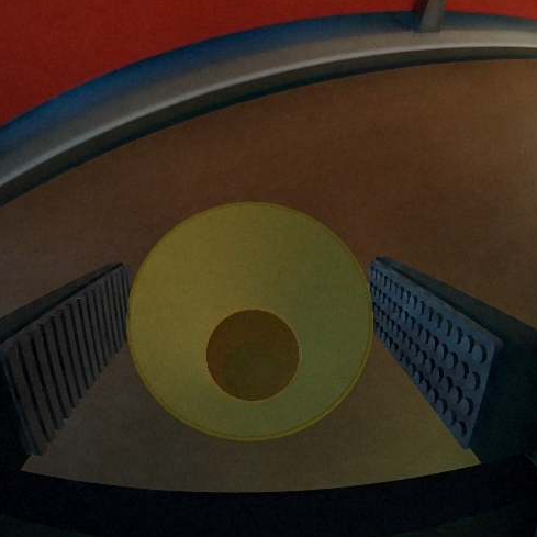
Query: Where along the depth axis is the yellow plastic cup at (252, 323), counting from the camera in mm?
Result: ~191 millimeters.
Query: Width of the yellow plastic cup at (252, 323) greater than 40 millimeters?
Result: Yes.
